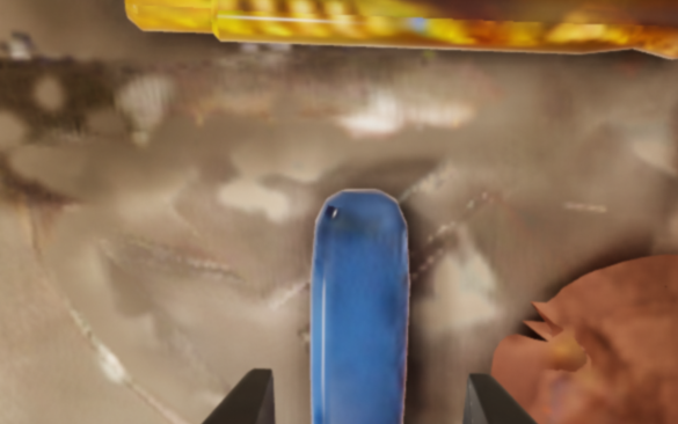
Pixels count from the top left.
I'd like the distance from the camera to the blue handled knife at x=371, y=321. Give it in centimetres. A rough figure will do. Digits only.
13

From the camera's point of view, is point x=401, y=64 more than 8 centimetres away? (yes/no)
Yes

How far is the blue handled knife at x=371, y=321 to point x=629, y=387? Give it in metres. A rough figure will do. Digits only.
0.04

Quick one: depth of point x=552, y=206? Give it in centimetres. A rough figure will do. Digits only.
14

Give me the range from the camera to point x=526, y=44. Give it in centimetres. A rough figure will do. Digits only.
12

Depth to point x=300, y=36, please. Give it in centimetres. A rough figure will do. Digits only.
12

